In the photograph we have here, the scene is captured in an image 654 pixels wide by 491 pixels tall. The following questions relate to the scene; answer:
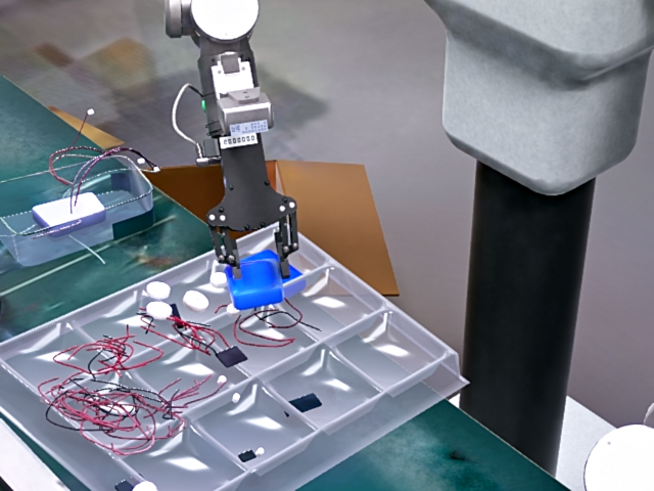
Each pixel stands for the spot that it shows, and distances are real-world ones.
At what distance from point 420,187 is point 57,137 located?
1.36 meters

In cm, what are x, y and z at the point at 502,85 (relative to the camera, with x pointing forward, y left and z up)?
(134.0, -17.4, 15.9)

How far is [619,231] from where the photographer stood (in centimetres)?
283.3

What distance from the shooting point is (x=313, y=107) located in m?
3.26

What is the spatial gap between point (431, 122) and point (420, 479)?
6.684 feet

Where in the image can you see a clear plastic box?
[125, 194]

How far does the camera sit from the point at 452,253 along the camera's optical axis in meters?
2.77

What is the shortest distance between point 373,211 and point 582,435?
1.774 ft

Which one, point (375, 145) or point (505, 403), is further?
point (375, 145)

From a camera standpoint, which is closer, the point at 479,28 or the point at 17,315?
the point at 479,28

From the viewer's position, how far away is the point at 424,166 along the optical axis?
3.04 metres

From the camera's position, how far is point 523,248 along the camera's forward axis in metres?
1.45

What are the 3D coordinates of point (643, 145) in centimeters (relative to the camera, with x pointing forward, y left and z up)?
(311.5, -72.9, 23.0)

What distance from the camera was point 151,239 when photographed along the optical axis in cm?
154.6

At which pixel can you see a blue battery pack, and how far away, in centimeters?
[264,286], 131.6 centimeters

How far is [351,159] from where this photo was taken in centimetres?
307.0

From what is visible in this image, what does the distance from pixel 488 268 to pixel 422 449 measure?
0.29m

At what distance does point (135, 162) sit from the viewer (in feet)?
10.04

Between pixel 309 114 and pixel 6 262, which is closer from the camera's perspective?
pixel 6 262
